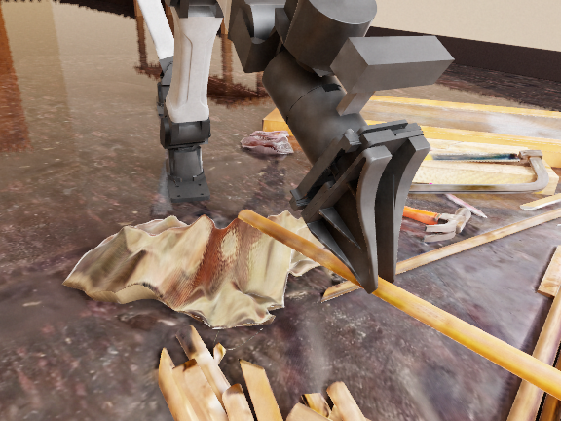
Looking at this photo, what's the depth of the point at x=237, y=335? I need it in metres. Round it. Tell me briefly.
0.52 m.
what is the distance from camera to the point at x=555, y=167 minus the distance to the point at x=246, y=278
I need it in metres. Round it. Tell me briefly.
Roughly 0.43 m farther from the camera.
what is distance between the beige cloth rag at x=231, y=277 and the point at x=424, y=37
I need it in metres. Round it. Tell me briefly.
Close to 0.36 m.
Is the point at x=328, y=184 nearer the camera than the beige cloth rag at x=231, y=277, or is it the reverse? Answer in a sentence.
It's the point at x=328, y=184.
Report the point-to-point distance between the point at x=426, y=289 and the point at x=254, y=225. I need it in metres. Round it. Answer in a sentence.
I get 0.25 m.
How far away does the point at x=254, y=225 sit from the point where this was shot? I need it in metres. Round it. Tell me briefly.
Roughly 0.52 m from the viewpoint.
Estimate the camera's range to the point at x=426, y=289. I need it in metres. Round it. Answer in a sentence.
It's about 0.61 m away.
